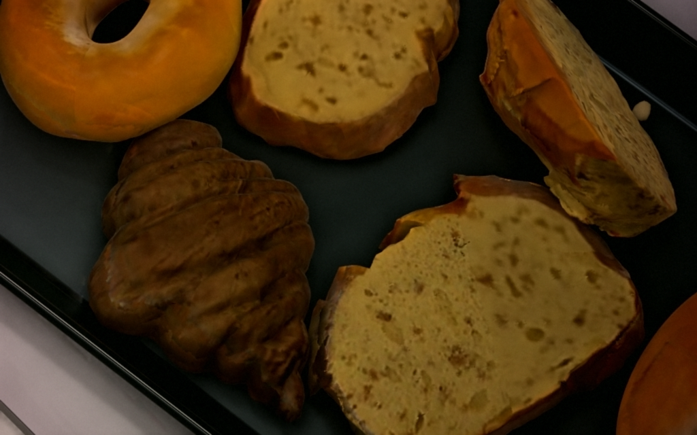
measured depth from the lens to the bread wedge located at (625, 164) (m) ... 0.87
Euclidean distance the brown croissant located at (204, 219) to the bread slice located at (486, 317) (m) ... 0.11
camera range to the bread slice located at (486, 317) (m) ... 0.87
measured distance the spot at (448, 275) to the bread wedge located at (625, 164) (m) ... 0.07
